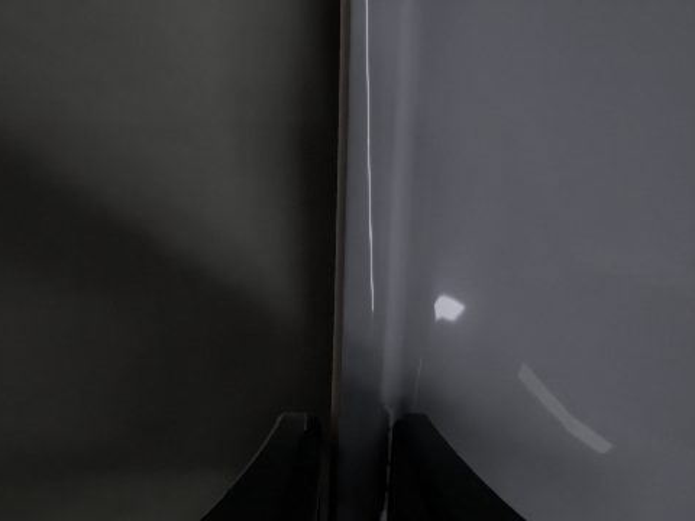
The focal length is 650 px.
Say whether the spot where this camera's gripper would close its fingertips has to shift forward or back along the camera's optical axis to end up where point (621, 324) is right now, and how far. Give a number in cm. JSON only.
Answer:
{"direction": "forward", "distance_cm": 2.0}

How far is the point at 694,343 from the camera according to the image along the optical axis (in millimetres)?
151

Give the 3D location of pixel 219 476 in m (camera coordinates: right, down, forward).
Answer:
(-0.026, 0.043, 0.129)

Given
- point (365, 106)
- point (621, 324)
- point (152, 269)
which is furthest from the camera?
point (621, 324)

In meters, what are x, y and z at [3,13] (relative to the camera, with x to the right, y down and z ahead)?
(-0.050, -0.036, 0.094)

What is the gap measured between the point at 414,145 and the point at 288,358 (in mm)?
49

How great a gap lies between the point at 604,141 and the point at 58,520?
0.12 meters

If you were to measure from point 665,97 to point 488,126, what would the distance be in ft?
0.13

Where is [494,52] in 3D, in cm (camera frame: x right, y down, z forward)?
(2.4, -3.5, 10.8)

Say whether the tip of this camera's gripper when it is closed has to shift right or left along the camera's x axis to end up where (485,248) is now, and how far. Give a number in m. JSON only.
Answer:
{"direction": "right", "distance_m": 0.024}

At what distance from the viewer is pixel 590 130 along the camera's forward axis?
0.395 feet

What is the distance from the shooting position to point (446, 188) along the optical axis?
0.11 m

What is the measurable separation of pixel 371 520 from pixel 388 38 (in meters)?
0.08

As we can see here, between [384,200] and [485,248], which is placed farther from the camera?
[485,248]

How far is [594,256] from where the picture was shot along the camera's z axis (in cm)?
13.0

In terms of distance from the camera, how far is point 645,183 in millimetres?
130

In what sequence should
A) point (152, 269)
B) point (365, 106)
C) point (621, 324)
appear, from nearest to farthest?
point (365, 106)
point (152, 269)
point (621, 324)

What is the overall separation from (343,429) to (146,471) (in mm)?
44

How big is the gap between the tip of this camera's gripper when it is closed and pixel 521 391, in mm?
38

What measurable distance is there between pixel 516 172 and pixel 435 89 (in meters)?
0.02

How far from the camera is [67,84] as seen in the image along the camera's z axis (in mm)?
100

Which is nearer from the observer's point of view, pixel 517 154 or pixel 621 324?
pixel 517 154

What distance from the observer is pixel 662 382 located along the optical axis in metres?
0.15

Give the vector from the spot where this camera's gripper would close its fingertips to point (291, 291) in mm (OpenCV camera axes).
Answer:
(-12, -31, 5)

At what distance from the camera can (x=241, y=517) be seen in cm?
8.0

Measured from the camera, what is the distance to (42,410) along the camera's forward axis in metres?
0.11
